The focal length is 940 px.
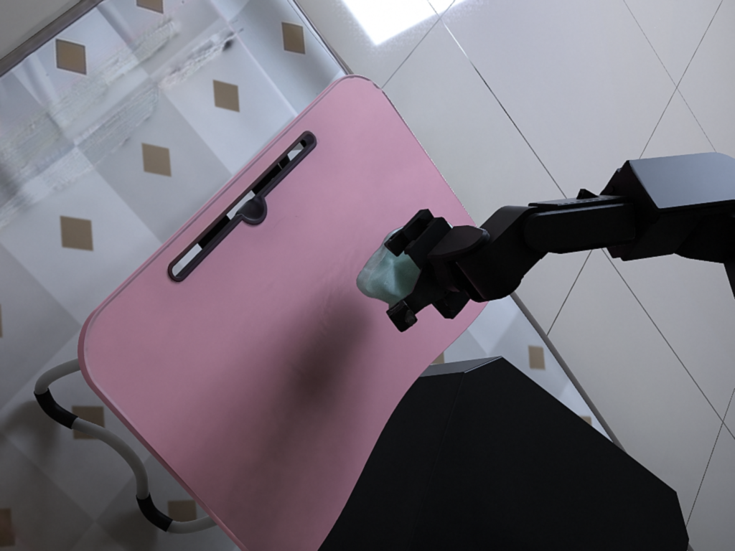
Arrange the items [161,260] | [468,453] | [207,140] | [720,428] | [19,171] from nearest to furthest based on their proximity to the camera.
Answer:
[161,260], [19,171], [468,453], [207,140], [720,428]

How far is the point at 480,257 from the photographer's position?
1034mm

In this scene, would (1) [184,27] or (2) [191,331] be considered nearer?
(2) [191,331]

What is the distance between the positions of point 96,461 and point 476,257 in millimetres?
587

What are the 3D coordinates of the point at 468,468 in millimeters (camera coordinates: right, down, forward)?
(143, 274, 1335)

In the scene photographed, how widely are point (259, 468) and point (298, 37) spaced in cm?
77.8

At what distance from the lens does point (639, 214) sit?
109.2 cm

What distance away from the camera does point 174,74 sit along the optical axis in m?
1.421

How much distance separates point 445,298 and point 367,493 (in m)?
0.382

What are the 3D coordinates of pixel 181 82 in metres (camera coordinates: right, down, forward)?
(-0.281, -0.293, 1.428)

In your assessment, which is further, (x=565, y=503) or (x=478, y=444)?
(x=565, y=503)

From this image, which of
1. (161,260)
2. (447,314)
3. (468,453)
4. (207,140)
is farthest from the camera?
(207,140)

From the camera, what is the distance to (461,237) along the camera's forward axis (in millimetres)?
1074

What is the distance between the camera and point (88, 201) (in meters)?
1.299

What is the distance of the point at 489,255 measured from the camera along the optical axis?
103.4 centimetres

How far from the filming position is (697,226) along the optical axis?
1.138 m

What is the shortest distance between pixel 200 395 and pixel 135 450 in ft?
0.877

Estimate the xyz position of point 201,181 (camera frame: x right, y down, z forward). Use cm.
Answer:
(-25.1, -14.1, 142.0)

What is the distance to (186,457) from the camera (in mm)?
1047

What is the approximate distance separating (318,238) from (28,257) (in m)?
0.381

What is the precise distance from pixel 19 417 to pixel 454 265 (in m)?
0.583

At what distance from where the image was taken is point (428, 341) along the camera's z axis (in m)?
1.311

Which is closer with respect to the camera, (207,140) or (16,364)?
(16,364)
